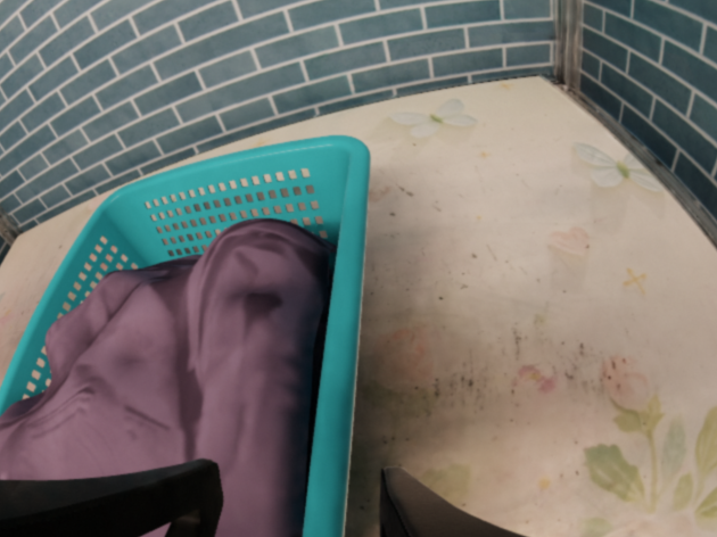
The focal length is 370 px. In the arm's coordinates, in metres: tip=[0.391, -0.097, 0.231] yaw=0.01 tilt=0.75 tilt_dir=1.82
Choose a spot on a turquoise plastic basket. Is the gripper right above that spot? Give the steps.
Turquoise plastic basket: pixel (334, 155)
Spot straight below the gripper: (390, 510)
Gap right in the picture ≈ -0.017 m
Gap up in the picture ≈ 0.210 m
Picture right, in the arm's axes = (cos(yaw), sin(yaw)) = (cos(0.01), sin(0.01)) = (1.000, 0.010)
Picture up, in the arm's axes = (-sin(yaw), cos(yaw)) = (-0.010, 1.000)
Move = gap right * picture right + gap up * picture up = -0.017 * (1.000, 0.010) + 0.210 * (-0.010, 1.000) = (-0.019, 0.210) m
Target = tip + move = (0.391, -0.097) + (-0.019, 0.210) = (0.372, 0.113) m
Distance to move = sqrt((-0.019)^2 + 0.210^2) = 0.211 m
Lined up (within 0.02 m)? 0.211 >= 0.02, so no
